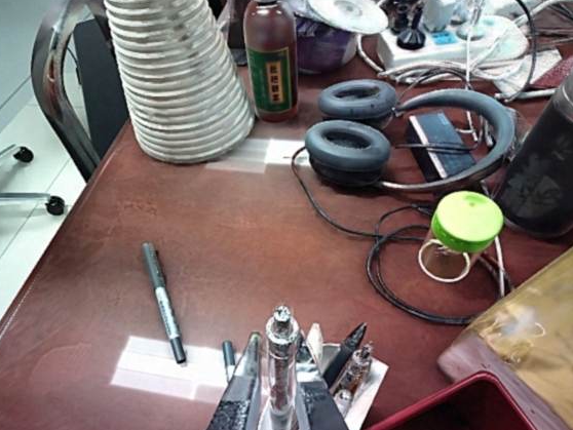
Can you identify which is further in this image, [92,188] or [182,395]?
[92,188]

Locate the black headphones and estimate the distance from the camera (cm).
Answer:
(355,145), 41.6 cm

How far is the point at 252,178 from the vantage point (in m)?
0.443

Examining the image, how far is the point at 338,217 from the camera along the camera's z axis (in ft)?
1.305

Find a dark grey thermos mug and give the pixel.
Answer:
(570,151)

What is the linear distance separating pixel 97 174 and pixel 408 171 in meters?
0.389

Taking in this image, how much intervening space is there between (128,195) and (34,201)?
1114mm

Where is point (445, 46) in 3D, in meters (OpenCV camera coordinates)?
(0.222, -0.234, 0.528)

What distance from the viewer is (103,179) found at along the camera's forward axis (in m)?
0.458

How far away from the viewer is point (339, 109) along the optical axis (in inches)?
17.00

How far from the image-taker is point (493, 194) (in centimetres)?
39.0

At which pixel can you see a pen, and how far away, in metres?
[281, 323], 0.094 metres

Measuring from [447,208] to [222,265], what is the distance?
21.8cm

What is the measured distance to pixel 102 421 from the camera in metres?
0.283

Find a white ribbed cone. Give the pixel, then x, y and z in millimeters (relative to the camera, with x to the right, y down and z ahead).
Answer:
(193, 85), at (-102, -140, 404)

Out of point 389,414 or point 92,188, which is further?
point 92,188

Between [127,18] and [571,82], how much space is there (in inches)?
15.23

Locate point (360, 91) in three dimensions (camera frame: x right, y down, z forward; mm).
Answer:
(91, -150, 456)

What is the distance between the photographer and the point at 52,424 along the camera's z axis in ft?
0.930

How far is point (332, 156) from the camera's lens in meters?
0.384

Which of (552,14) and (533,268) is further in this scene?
(552,14)

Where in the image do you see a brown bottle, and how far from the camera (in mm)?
[278,65], 435 mm
